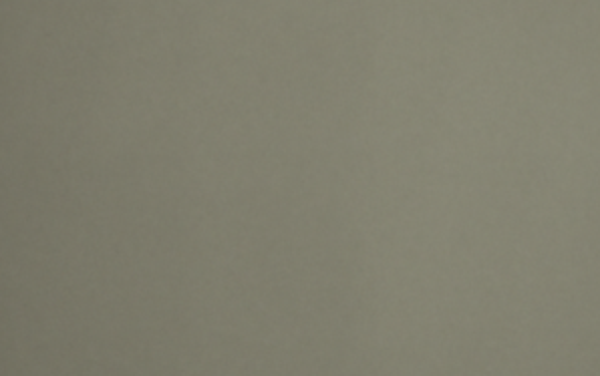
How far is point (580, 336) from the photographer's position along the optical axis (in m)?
0.66

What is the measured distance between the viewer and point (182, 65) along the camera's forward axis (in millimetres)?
577

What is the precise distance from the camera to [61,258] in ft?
1.94

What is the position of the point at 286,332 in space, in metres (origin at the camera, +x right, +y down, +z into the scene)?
(-0.002, 0.018, 0.624)

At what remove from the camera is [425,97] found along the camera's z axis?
604 millimetres

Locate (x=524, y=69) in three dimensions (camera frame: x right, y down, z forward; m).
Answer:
(0.028, -0.015, 0.610)

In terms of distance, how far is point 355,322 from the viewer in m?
0.63

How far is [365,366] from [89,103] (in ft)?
0.26

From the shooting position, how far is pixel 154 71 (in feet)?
1.89

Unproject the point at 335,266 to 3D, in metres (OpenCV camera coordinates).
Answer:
(0.004, 0.010, 0.620)

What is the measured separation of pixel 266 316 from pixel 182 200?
0.03m

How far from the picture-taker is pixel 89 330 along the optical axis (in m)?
0.60

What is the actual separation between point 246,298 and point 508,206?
0.125ft

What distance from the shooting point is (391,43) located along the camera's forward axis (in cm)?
59.3

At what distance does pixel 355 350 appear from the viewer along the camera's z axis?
2.082 ft

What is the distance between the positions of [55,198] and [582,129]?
0.257ft
